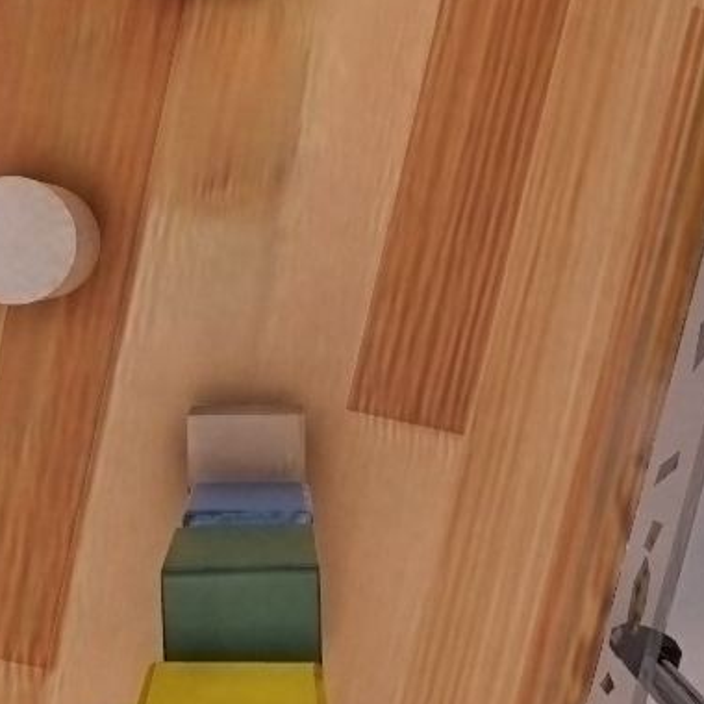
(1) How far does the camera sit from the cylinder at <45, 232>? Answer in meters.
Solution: 0.216
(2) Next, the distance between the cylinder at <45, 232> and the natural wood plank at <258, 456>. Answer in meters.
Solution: 0.073
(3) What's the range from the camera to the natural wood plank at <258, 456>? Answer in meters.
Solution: 0.240
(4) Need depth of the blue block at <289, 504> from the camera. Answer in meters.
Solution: 0.218
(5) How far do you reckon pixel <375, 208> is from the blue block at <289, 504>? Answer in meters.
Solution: 0.079
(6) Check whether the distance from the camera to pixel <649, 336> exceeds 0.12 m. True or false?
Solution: true
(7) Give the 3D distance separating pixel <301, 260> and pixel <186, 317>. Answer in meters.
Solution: 0.033
